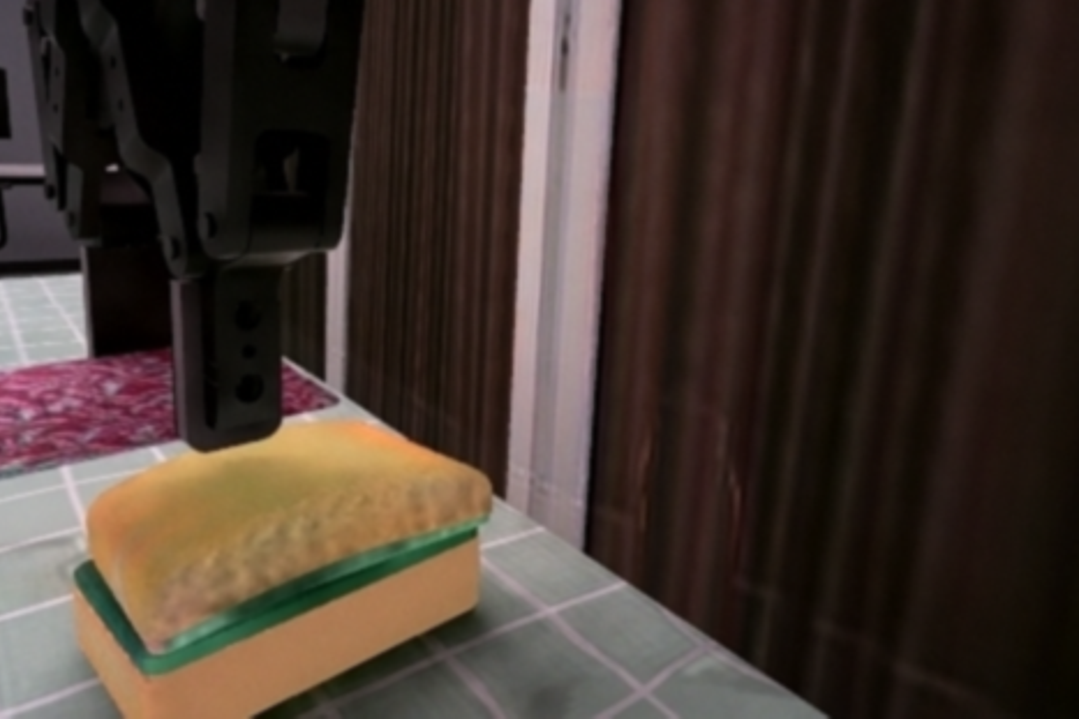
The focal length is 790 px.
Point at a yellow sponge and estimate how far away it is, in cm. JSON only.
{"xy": [185, 579], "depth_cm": 18.6}
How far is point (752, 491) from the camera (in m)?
0.413
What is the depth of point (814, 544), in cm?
39.7
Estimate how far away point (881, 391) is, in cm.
36.8
